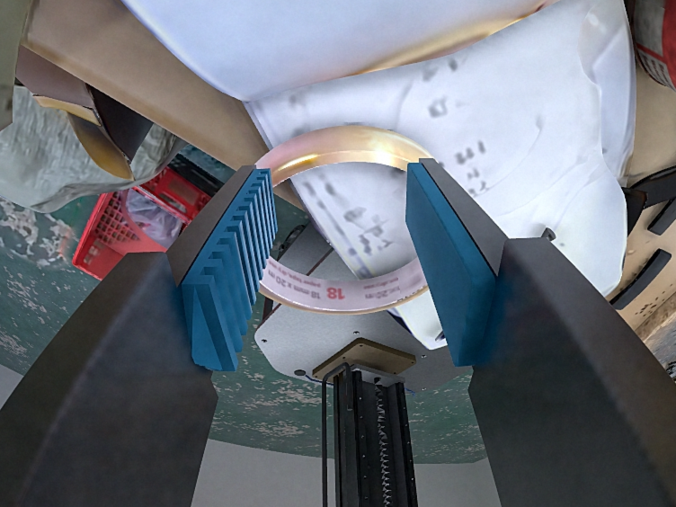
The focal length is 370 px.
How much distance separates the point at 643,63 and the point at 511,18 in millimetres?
79

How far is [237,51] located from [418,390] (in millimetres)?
1006

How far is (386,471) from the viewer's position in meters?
0.616

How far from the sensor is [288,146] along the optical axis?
0.115 m

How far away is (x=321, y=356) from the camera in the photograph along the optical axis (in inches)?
31.49

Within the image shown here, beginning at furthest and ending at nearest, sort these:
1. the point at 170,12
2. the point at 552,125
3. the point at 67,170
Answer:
the point at 67,170 → the point at 552,125 → the point at 170,12

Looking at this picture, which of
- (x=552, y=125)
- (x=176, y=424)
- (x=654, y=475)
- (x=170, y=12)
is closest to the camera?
(x=654, y=475)

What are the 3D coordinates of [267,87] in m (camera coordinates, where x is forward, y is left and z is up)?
(0.095, 0.020, 0.046)

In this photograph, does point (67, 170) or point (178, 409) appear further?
point (67, 170)

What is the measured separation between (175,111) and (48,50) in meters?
0.063

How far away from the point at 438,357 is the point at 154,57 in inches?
32.95

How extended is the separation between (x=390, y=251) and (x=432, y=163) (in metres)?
0.085

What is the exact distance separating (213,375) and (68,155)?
5.120ft

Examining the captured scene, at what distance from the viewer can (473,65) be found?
100 millimetres

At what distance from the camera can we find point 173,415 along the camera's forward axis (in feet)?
0.124

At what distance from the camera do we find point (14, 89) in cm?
30.7

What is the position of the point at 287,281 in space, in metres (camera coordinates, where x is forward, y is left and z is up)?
(0.161, 0.022, -0.012)

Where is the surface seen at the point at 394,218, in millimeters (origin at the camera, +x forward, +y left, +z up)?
(148, -23, 14)

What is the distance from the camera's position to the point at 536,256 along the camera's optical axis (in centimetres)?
3.5

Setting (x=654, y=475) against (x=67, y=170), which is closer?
(x=654, y=475)

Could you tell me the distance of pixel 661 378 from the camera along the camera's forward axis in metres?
0.019

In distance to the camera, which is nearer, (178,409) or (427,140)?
(178,409)

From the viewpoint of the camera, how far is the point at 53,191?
47.7 centimetres
